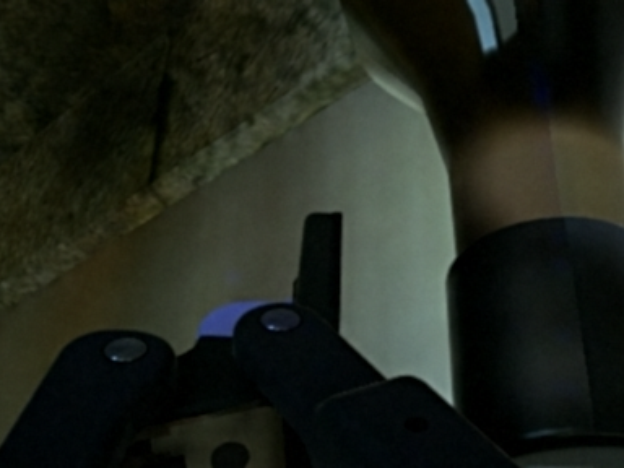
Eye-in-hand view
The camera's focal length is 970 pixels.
Q1. Could you estimate how far the spot at (43, 15) is from the camera? A rough figure will do.
A1. 19 in

Q2. Where along the depth axis is the spot at (340, 86), counting from the camera? A rough figure will do.
A2. 14 in

Q3. What is the distance between the camera and the spot at (134, 169)? A rough figure will do.
A3. 17 in

Q4. Which is closer: the spot at (38, 57), the spot at (134, 397)?
A4. the spot at (134, 397)

Q5. Tell me how far it is between the spot at (134, 169) and the spot at (231, 387). A rough figure will do.
A5. 13 in

Q6. So how far away from us is the spot at (70, 294) in this picture? A rough figure will do.
A6. 18 in

Q7. what is distance of the spot at (231, 387) to the camera
A rough figure will do.
A7. 5 in

